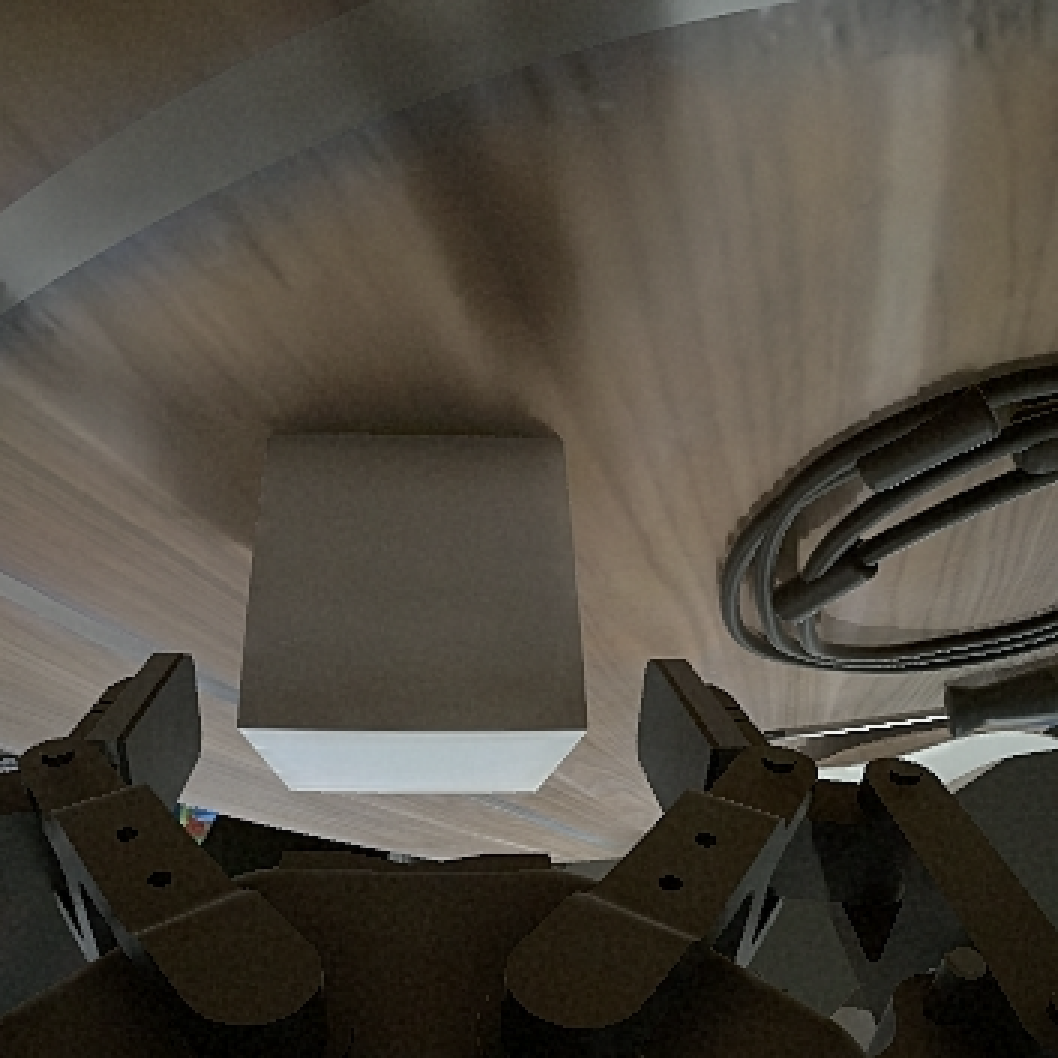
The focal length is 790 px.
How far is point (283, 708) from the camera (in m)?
0.138
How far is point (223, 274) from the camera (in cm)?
12.2
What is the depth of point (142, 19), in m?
0.078
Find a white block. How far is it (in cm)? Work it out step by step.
Pixel: (397, 582)
Edges: (246, 614), (581, 614)
Size in pixels = 581 - 246 = 335 px
Real size ≈ 6.4 cm
Distance = focal length * real size / size in pixels = 790 * 6.4 / 335 = 15.1 cm
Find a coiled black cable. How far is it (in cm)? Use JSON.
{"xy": [957, 442], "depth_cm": 14.7}
